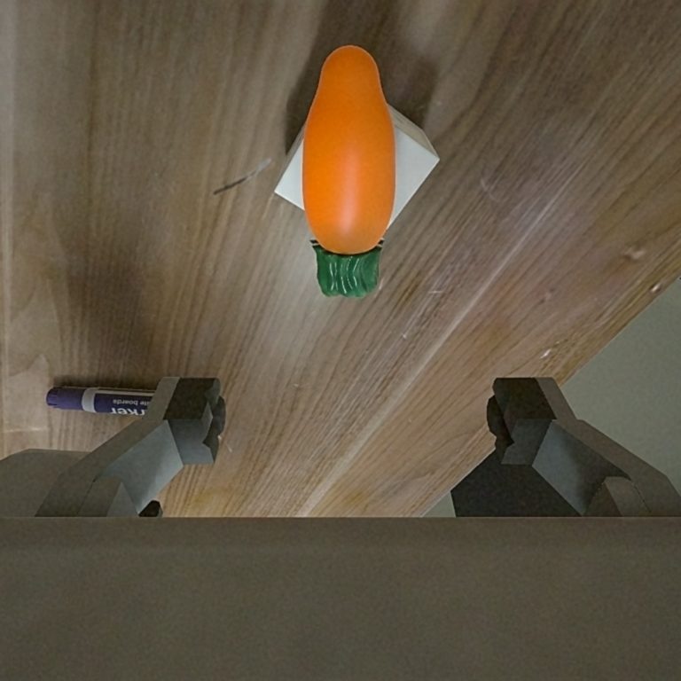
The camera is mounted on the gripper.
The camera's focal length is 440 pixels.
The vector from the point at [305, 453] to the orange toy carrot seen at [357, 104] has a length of three hundred six millimetres.
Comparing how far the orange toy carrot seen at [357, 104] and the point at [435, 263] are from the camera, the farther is the point at [435, 263].
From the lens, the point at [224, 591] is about sixty-seven millimetres away.
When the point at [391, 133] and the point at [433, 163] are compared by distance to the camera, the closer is the point at [391, 133].
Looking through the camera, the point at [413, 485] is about four hundred twenty-four millimetres away.
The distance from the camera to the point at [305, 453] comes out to three hundred ninety-five millimetres.
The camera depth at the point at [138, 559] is seventy-one millimetres.
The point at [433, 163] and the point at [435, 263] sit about ninety-four millimetres from each other.
